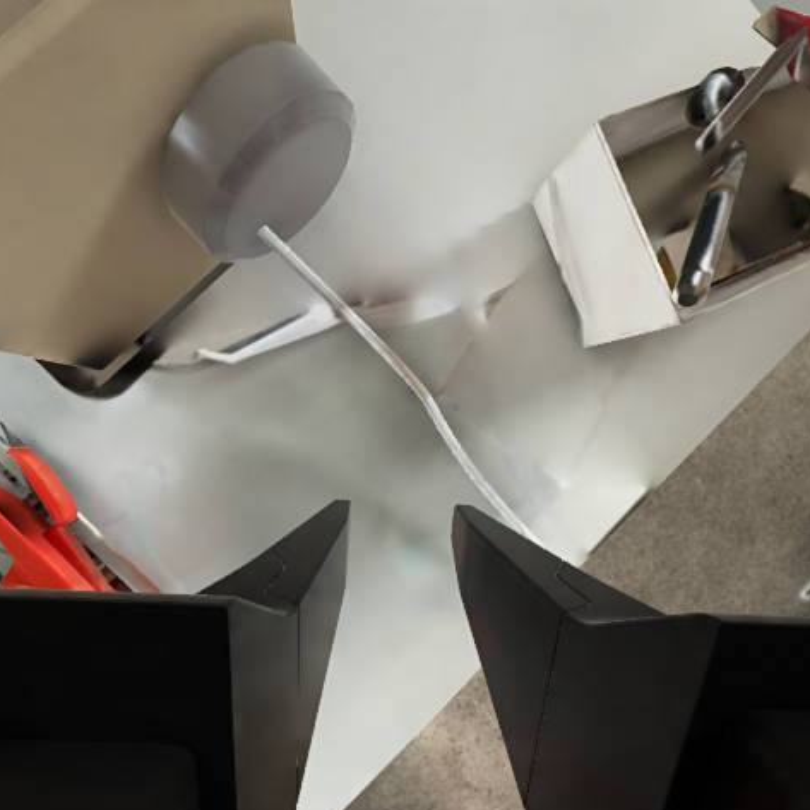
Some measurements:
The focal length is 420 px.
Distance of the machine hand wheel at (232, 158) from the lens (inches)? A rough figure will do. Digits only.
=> 4
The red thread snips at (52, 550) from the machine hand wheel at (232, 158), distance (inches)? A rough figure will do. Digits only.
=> 7
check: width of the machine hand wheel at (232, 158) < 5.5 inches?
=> Yes.
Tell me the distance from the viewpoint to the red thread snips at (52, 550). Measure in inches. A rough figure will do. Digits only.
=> 7
